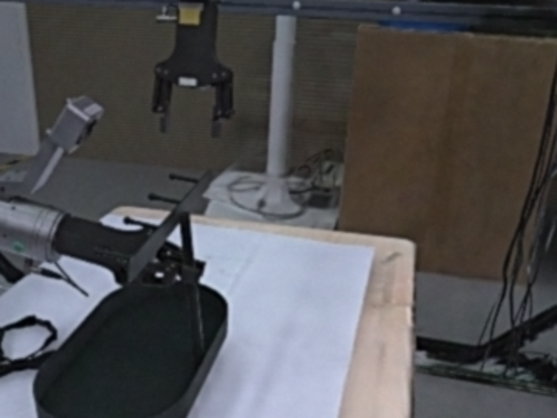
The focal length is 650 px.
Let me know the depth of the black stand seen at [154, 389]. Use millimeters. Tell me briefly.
Its depth is about 659 mm.

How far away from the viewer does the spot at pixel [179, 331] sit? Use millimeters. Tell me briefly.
Around 767 mm.

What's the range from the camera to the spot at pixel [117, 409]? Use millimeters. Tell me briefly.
About 626 mm from the camera.

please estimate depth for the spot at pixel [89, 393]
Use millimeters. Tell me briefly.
646 mm, roughly.

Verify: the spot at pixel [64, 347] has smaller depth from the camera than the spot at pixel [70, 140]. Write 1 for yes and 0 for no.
0

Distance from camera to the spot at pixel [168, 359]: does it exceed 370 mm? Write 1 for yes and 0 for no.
1

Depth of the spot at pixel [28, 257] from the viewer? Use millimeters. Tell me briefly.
Its depth is about 649 mm.

